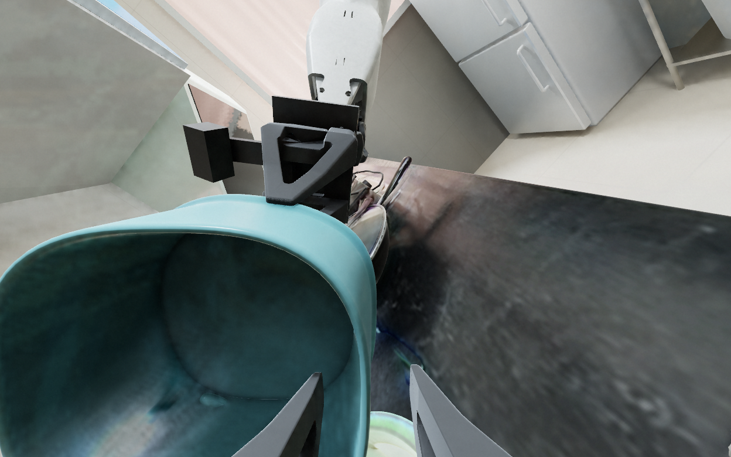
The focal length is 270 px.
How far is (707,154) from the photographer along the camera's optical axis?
3.329ft

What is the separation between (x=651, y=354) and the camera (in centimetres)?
21.8

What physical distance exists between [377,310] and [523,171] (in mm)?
1613

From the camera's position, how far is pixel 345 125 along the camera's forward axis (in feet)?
0.692

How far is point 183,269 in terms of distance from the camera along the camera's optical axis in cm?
14.8

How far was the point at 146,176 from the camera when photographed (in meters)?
0.682

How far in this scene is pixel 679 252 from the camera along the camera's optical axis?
0.246m

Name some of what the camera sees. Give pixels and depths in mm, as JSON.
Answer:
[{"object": "wok", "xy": [379, 258], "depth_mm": 541}, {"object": "grey panel", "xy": [103, 10], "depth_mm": 369}]

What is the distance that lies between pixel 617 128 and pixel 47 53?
6.552 feet

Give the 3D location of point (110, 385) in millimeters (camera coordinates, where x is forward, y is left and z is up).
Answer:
(126, 119, -74)

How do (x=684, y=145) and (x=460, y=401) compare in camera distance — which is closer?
(x=460, y=401)

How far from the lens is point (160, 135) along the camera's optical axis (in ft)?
2.176

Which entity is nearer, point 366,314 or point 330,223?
point 366,314

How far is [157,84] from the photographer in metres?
0.549

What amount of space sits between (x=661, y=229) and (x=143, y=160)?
0.944m

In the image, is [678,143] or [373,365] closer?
[373,365]

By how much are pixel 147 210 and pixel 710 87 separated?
2135 mm

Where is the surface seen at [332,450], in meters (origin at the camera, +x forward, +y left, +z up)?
(0.122, 0.015, -0.100)
